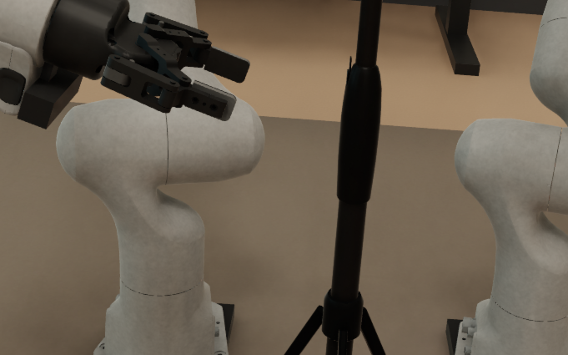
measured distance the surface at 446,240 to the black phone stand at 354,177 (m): 0.93
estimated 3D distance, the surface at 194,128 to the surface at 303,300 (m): 0.48
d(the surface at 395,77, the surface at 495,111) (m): 0.33
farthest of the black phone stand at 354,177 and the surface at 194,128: surface at 194,128
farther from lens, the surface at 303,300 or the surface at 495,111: surface at 495,111
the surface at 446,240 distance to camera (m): 1.72
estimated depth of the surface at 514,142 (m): 1.14
